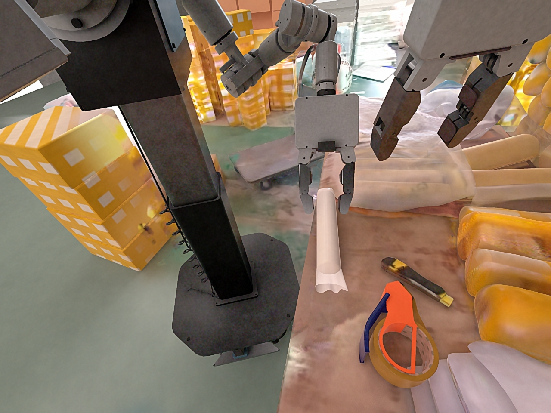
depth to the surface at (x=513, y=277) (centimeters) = 42.0
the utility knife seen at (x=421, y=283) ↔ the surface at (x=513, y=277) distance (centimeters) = 13.8
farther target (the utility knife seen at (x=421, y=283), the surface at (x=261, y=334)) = surface at (x=261, y=334)
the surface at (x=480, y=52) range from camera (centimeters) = 27.7
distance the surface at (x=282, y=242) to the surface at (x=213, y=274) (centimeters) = 41.1
